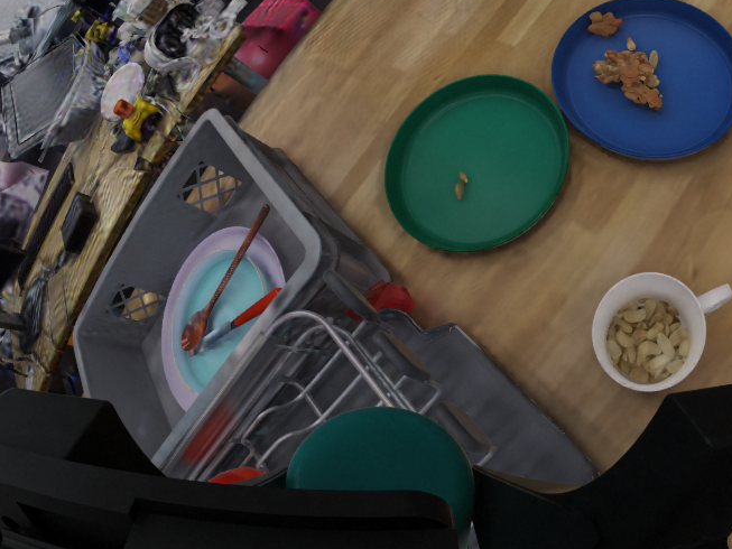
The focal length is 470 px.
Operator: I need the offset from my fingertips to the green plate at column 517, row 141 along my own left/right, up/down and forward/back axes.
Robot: Right: 134 mm / up: 65 mm / forward: 317 mm.
